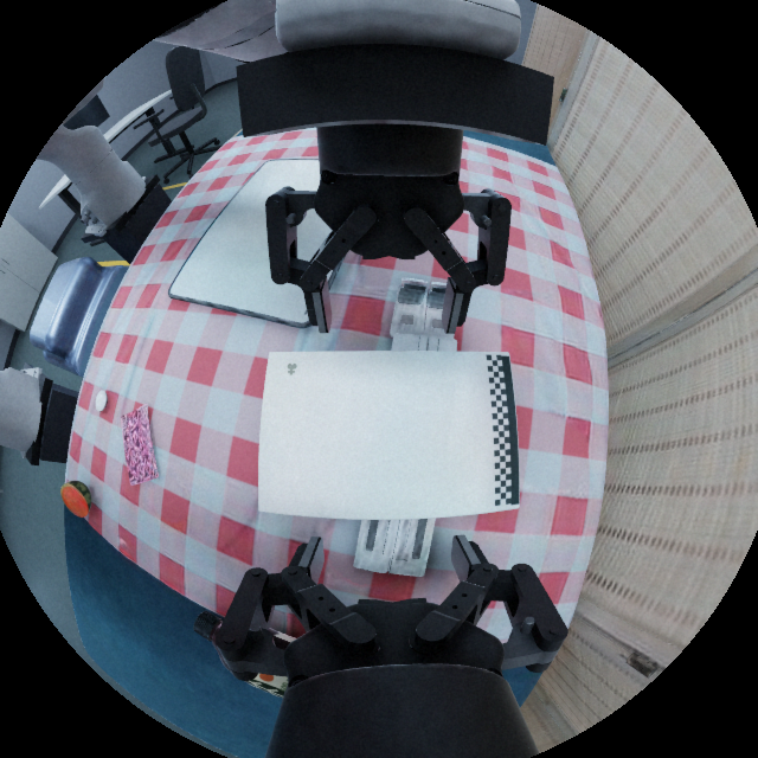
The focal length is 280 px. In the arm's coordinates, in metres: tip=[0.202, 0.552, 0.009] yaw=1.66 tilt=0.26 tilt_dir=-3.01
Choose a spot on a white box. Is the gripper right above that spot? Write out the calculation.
White box: pixel (319, 449)
Going straight down, the gripper lands at: (387, 529)
Offset right in the image ≈ -0.046 m
Offset up in the image ≈ 0.066 m
Image right, in the arm's axes = (cos(yaw), sin(yaw)) = (cos(1.66), sin(1.66)) = (-0.089, 0.996)
Image up, in the arm's axes = (-sin(yaw), cos(yaw)) = (-0.996, -0.089)
Move = offset right · image right + offset up · image up = -0.046 · (-0.089, 0.996) + 0.066 · (-0.996, -0.089) = (-0.062, -0.052) m
New position = tip + move = (0.202, 0.552) + (-0.062, -0.052) = (0.140, 0.500) m
Distance to move = √((-0.062)² + (-0.052)²) = 0.081 m
Lined up (within 0.02 m)? 0.081 ≥ 0.02, so no
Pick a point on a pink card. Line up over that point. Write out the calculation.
Pink card: pixel (132, 425)
Going straight down, the gripper lands at: (387, 529)
Offset right in the image ≈ -0.306 m
Offset up in the image ≈ 0.074 m
Image right, in the arm's axes = (cos(yaw), sin(yaw)) = (cos(1.66), sin(1.66)) = (-0.089, 0.996)
Image up, in the arm's axes = (-sin(yaw), cos(yaw)) = (-0.996, -0.089)
Move = offset right · image right + offset up · image up = -0.306 · (-0.089, 0.996) + 0.074 · (-0.996, -0.089) = (-0.046, -0.311) m
New position = tip + move = (0.202, 0.552) + (-0.046, -0.311) = (0.156, 0.241) m
Distance to move = √((-0.046)² + (-0.311)²) = 0.314 m
Already lined up (within 0.02 m)? 0.314 ≥ 0.02, so no
